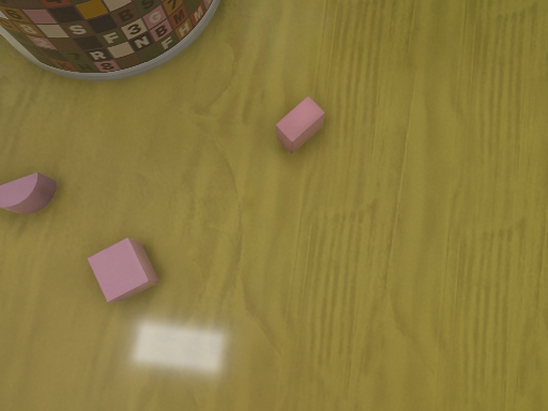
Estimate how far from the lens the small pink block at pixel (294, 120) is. 329 mm.
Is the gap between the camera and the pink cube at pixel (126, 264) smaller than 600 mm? Yes.
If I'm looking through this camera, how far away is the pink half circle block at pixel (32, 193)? 327 mm.
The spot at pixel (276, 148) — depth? 356 mm.
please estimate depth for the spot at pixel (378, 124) 357 mm.
